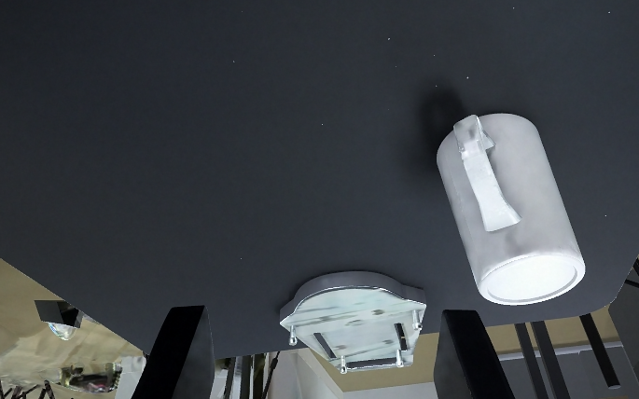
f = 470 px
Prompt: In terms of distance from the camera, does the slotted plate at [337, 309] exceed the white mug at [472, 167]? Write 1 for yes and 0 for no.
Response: 1

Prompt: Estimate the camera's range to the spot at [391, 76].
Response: The depth of the spot at [391, 76] is 13.3 inches.

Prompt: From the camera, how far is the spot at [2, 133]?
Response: The distance from the camera to the spot at [2, 133] is 14.8 inches.

